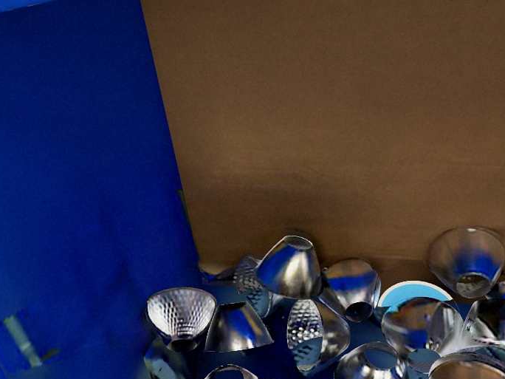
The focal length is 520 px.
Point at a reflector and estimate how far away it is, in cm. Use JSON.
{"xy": [355, 283], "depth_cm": 54.1}
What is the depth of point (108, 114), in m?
0.448
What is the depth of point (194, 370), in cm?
55.7
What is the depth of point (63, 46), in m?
0.388
